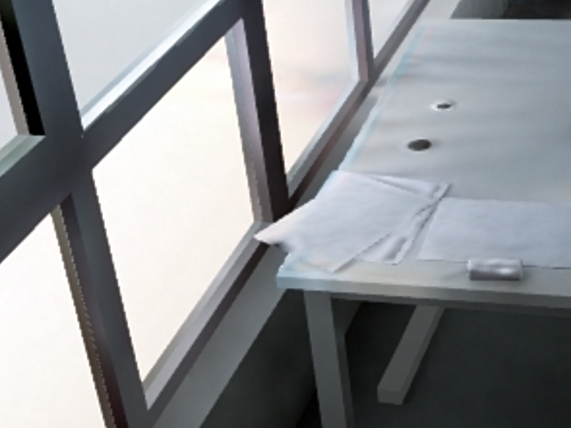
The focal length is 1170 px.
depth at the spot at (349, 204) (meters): 2.3
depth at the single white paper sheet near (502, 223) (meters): 2.1
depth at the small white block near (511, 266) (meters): 2.0
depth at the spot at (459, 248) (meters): 2.1
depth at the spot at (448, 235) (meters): 2.1
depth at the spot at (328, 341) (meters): 2.2
